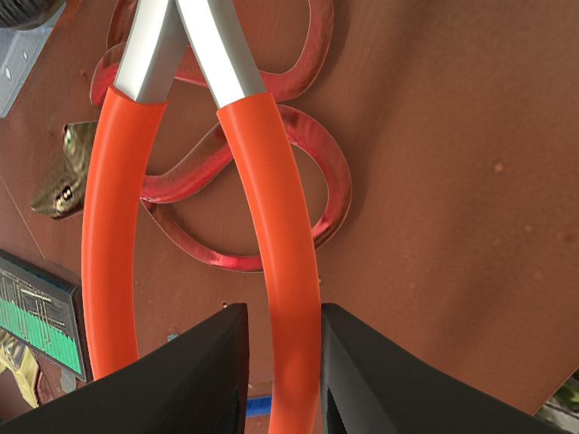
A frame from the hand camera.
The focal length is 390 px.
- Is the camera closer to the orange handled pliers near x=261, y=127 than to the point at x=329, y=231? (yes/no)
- yes
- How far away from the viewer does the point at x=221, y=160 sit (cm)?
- around 13.1 cm
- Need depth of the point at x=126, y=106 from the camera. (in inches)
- around 2.4 in
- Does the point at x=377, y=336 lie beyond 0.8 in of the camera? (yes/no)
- yes
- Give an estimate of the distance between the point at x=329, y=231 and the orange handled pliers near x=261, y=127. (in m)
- around 0.069 m
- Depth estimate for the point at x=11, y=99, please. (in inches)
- around 8.1 in
